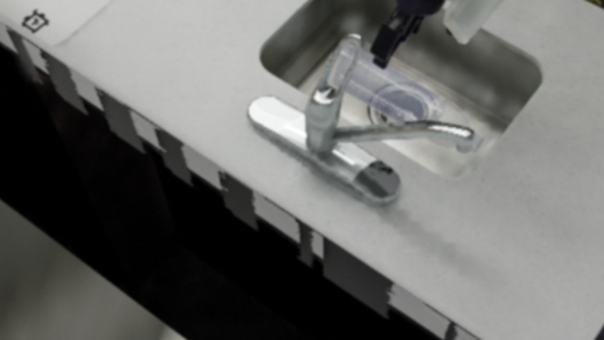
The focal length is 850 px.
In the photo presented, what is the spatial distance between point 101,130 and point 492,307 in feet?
2.706

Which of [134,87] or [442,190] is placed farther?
[134,87]

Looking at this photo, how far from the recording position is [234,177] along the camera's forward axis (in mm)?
1095

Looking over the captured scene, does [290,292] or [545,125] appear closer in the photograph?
[545,125]

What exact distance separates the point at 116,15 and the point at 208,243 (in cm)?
73.3

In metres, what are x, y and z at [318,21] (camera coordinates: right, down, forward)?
(0.028, -0.251, 1.439)

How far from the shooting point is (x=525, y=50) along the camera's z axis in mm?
1285

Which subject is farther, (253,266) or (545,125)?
(253,266)

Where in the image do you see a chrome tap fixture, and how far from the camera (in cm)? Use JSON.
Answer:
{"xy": [324, 125], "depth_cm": 111.7}

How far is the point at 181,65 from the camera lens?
50.53 inches

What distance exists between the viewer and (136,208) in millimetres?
1817

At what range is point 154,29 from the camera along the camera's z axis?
1323mm

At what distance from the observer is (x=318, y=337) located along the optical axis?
1.918m

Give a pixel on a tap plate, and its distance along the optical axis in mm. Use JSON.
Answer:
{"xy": [378, 180], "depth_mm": 1152}

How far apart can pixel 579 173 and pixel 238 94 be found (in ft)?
1.644

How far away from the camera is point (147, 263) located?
199.7cm

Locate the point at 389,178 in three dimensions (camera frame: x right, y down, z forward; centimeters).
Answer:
(11.9, 1.2, 115.5)

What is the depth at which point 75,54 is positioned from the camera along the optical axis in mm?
1299

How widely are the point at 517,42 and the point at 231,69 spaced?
439 mm
